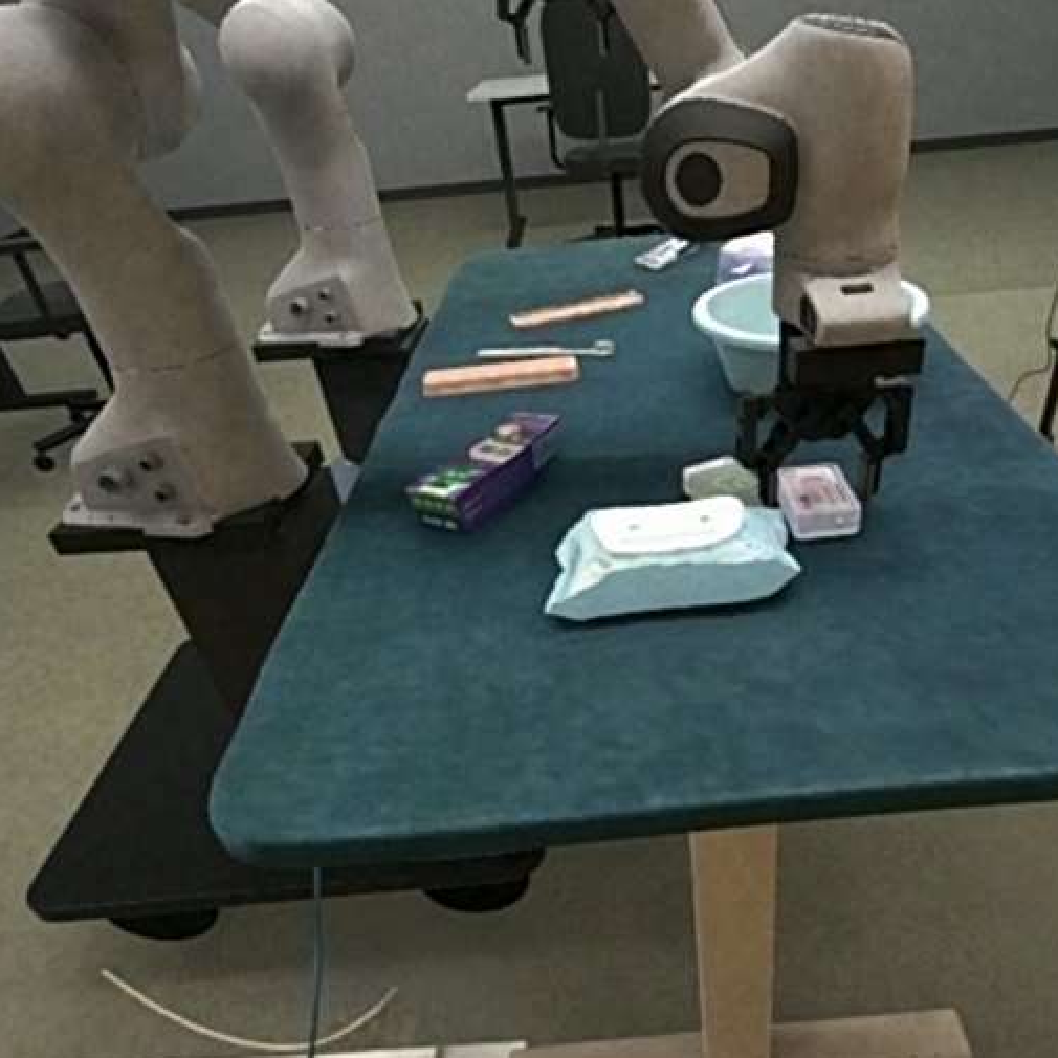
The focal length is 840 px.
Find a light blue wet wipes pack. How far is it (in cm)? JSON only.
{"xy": [658, 543], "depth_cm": 62.5}
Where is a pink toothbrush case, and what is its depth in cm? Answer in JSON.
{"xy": [518, 371], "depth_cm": 103.2}
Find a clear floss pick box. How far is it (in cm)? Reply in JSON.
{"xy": [805, 495], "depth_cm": 72.3}
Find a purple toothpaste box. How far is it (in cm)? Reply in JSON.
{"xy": [455, 485], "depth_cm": 75.2}
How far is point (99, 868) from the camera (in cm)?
119.6
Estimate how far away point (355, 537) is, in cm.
77.4
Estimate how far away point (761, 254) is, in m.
1.163
